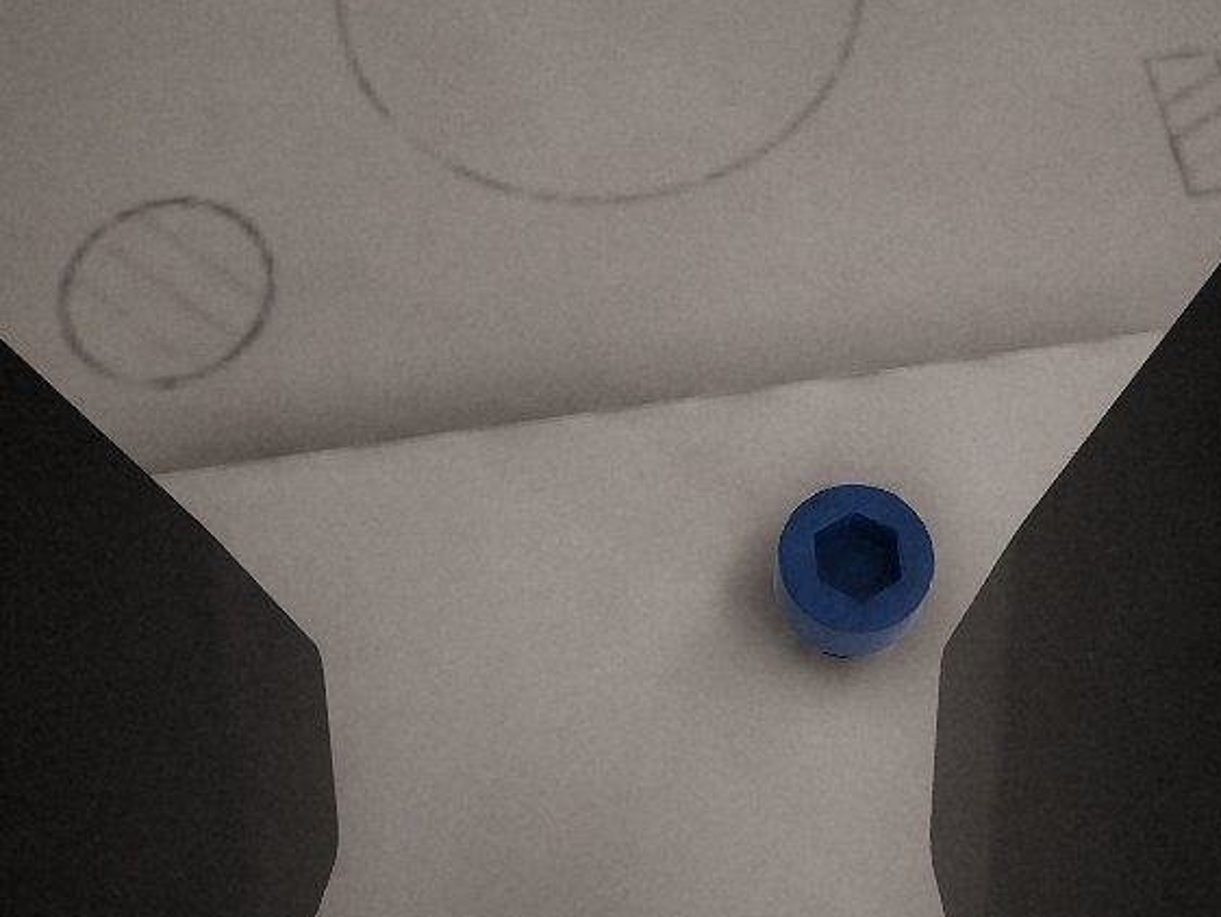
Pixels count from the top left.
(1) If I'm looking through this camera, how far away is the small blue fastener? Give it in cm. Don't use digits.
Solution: Twelve centimetres.
